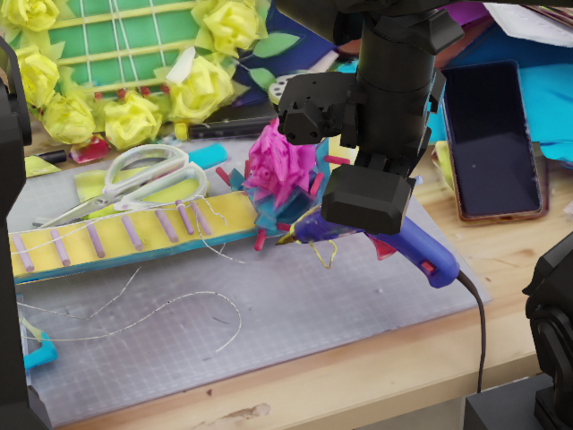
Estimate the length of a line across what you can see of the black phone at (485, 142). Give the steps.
Physical span ~ 7.6 cm
Endpoints: (447, 149), (530, 136)
Apparent span = sqrt((530 - 447)**2 + (149 - 136)**2) = 84 px
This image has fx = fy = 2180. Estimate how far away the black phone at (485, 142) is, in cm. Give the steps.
Depth = focal length * physical span / apparent span = 2180 * 7.6 / 84 = 197.2 cm
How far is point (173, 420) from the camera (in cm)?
171.1
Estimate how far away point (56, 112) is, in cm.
194.5
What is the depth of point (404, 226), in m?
1.75
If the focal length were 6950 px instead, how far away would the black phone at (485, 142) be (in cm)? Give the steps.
Depth = focal length * physical span / apparent span = 6950 * 7.6 / 84 = 628.8 cm
